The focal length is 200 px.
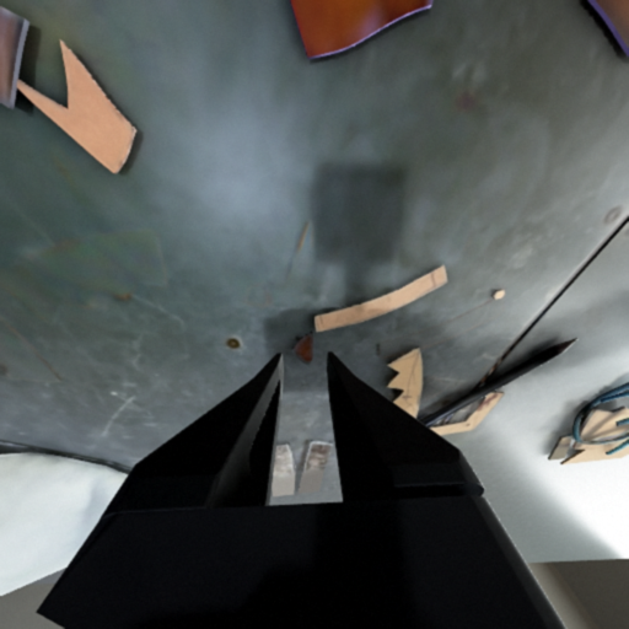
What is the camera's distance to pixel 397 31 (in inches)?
2.94

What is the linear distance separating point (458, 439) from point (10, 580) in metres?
0.419

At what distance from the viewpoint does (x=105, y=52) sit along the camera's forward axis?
72 millimetres

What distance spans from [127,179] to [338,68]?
101 mm

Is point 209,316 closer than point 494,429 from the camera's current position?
Yes

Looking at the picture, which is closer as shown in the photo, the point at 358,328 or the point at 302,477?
the point at 358,328

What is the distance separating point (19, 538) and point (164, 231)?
0.919ft

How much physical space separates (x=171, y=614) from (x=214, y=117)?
0.136 metres

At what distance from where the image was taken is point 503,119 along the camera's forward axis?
3.51 inches

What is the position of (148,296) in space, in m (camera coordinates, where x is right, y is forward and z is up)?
(-0.098, 0.117, 0.010)

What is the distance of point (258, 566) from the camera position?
3.0cm

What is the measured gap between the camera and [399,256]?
0.379 ft

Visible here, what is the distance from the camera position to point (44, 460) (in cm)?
17.4

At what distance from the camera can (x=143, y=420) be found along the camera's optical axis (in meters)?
0.168

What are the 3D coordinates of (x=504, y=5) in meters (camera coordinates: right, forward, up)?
(0.070, 0.073, 0.114)

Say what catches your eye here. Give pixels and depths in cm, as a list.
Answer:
- small tan notched leather scrap (93, 111): 7.6 cm
- curved tan strip (377, 305): 12.7 cm
- tan zigzag scrap (407, 371): 15.7 cm
- small triangular scrap (307, 353): 14.2 cm
- mottled leather strip (312, 463): 21.6 cm
- dark pointed pen (546, 358): 15.5 cm

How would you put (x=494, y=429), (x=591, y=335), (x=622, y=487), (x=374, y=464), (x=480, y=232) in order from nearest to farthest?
(x=374, y=464), (x=480, y=232), (x=591, y=335), (x=494, y=429), (x=622, y=487)

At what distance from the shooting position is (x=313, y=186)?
9.6 cm
